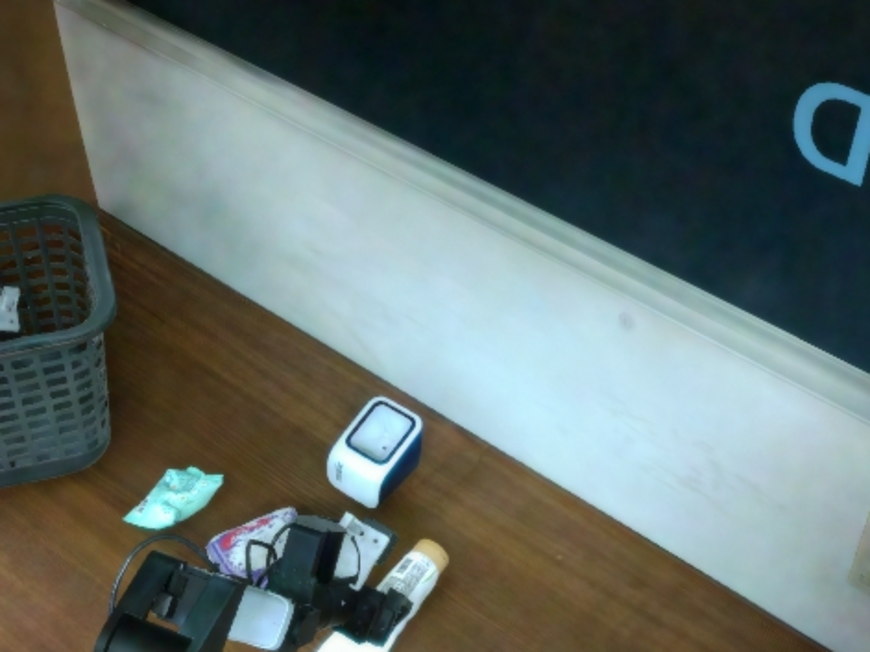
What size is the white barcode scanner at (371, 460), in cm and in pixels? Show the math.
Physical size: about 14.0 cm
Endpoints: (345, 494), (411, 412)
Apparent size = sqrt((411 - 345)^2 + (494 - 412)^2) = 105 px
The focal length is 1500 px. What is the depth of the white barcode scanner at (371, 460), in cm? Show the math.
Depth = focal length * physical size / apparent size = 1500 * 14.0 / 105 = 200.0 cm
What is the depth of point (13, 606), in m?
1.886
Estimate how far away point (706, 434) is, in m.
1.748
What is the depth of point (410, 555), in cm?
187.3
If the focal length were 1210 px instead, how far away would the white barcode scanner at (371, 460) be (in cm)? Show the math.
Depth = focal length * physical size / apparent size = 1210 * 14.0 / 105 = 161.3 cm
